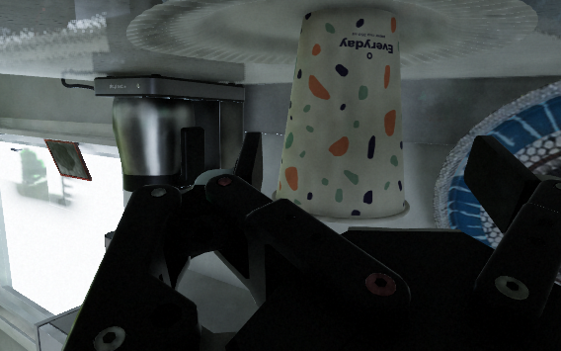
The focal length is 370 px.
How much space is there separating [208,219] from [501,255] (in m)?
0.074

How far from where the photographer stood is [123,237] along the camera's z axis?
0.294 feet

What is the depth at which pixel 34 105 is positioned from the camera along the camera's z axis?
1431 millimetres

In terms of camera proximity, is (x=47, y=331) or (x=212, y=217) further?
(x=47, y=331)

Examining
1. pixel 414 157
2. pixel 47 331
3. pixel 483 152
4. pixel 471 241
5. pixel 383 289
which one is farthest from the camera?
pixel 47 331

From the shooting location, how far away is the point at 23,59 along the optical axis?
476 mm

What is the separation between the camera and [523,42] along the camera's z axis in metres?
0.290

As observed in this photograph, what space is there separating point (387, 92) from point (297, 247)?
15.0 cm

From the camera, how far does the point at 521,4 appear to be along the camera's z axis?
0.149 m

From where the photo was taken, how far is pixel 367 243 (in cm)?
9.2

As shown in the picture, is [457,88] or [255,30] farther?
[457,88]

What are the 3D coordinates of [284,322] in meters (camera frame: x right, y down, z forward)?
(0.001, 0.029, 0.072)

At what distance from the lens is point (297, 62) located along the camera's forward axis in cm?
22.0

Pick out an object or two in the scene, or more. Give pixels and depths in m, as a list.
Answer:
- patterned paper cup [348,106]: 0.199 m

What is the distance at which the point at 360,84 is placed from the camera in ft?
0.653

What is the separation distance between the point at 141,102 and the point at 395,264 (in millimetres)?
651

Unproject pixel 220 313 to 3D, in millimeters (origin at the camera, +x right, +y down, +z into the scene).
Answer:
(-131, 305, 817)

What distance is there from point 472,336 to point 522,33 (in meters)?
0.190
